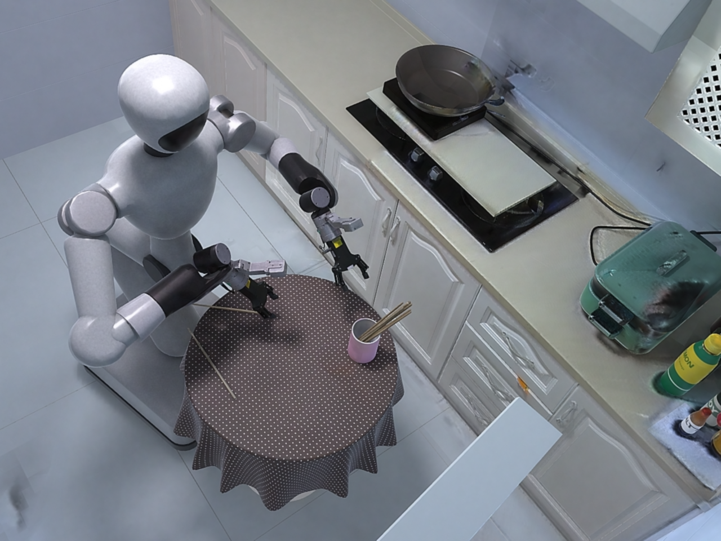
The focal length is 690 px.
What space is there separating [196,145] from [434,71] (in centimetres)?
106.0

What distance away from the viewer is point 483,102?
7.408 feet

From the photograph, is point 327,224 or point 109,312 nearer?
point 109,312

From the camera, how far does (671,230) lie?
201.4 cm

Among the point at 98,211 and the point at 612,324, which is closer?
the point at 98,211

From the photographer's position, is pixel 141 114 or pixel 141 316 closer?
pixel 141 114

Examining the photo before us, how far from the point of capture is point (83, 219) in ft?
5.08

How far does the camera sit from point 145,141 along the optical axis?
4.951ft

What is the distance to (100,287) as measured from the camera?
5.133 feet

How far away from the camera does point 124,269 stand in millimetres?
2200

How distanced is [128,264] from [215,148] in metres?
0.64

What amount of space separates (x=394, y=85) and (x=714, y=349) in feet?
4.32

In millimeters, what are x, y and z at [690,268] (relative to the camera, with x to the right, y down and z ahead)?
(930, -6, 1933)

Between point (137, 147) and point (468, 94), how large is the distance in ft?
3.95

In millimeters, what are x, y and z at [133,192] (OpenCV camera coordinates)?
(-533, -183, 1613)

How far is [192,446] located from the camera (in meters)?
2.45

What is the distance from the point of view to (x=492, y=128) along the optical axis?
2.37 meters
